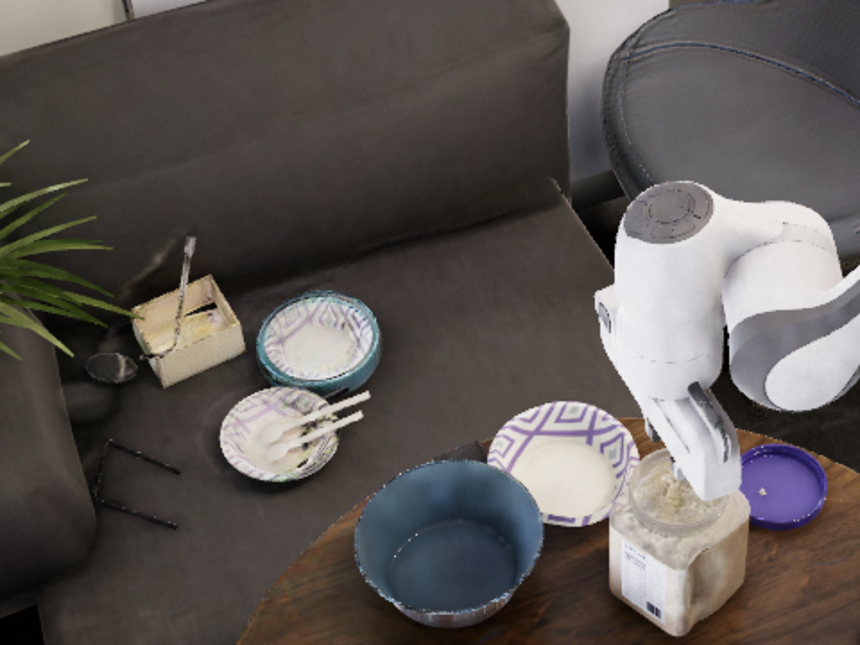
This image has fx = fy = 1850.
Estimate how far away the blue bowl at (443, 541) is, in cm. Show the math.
Actual span ≈ 15.7 cm
Edge pixels: (383, 486), (515, 588)
Span in pixels = √((515 - 383)² + (588 - 486)²) = 167 px
Distance from the camera = focal length × actual span / span in pixels = 1850 × 15.7 / 167 = 173.9 cm
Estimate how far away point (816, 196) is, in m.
2.967
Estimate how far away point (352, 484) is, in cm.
263.9
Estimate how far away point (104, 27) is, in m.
2.807
